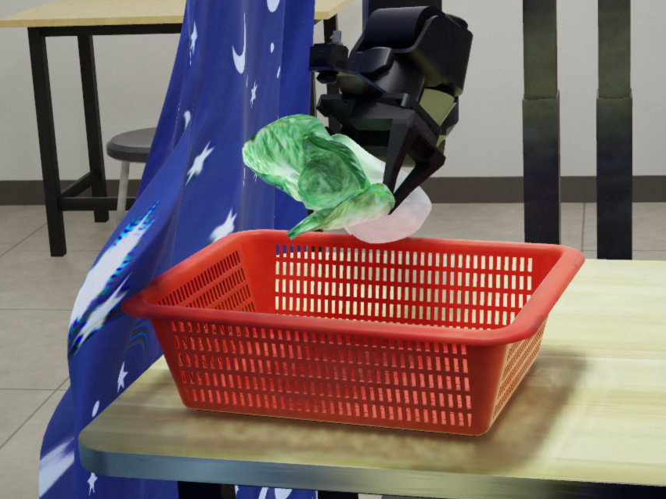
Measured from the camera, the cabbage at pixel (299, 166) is 4.4 ft away.
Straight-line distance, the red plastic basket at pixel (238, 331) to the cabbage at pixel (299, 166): 0.6 ft.
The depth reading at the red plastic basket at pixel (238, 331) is 4.6 ft.
